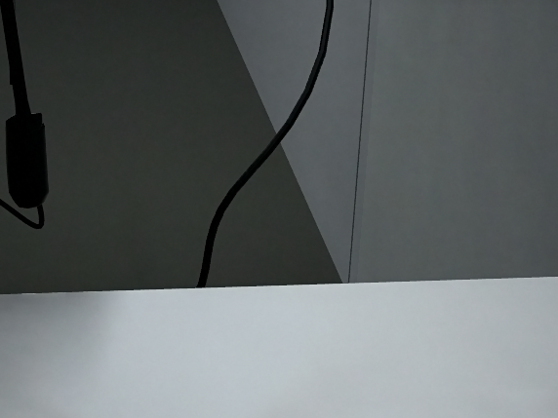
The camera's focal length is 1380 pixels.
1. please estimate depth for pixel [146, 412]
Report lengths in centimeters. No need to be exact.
27 centimetres or so.
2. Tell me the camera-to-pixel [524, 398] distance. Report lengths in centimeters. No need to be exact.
Pixel [524, 398] sits about 28 centimetres away.
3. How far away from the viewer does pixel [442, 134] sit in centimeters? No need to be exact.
About 128 centimetres.
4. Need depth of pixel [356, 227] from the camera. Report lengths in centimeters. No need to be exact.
Around 164 centimetres.
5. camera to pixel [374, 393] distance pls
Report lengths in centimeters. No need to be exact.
It's 28 centimetres away.
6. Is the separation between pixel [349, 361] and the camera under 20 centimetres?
No
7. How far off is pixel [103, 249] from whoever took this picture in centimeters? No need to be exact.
177 centimetres from the camera.
